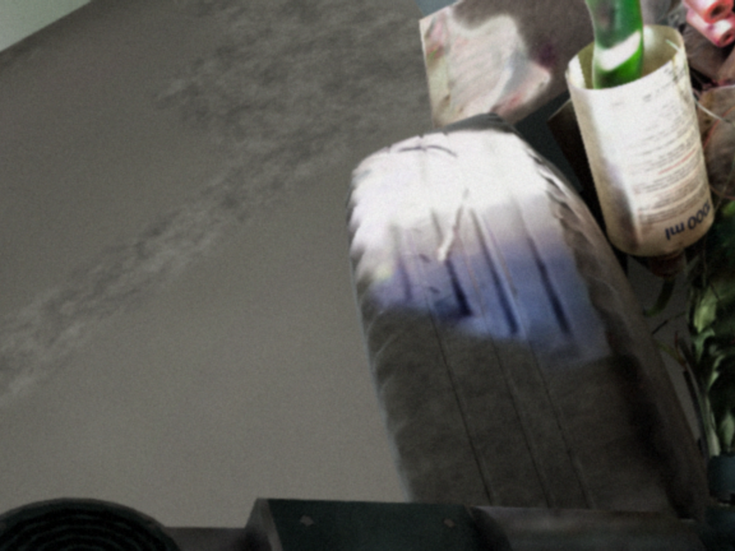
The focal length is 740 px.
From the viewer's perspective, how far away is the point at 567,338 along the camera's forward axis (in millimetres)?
480

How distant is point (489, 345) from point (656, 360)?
12.7cm

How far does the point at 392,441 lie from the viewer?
1.737 ft

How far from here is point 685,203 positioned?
0.569m

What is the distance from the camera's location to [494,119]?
0.677 meters

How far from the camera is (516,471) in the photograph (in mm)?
463

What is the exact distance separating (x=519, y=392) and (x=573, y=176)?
0.694 meters

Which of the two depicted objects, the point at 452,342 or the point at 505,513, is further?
the point at 452,342

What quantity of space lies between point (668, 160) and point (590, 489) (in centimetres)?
25.2

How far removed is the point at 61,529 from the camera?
0.785 ft

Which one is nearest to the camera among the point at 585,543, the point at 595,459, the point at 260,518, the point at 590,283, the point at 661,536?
the point at 260,518

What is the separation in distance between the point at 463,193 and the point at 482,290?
9.8 centimetres

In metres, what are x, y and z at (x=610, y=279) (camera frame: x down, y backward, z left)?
(0.003, -0.529, -0.176)

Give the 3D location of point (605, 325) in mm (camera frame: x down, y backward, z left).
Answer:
(33, -479, -156)

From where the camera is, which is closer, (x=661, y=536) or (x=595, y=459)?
(x=661, y=536)

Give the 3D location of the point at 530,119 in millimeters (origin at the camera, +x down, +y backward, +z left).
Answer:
(-217, -1015, -226)

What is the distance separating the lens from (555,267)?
0.505 m

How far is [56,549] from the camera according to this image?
9.25 inches

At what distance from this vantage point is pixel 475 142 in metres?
0.632

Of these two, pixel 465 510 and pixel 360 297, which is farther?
pixel 360 297

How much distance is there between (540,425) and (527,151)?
239 millimetres

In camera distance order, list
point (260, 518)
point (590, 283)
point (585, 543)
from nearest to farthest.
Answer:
point (260, 518) → point (585, 543) → point (590, 283)
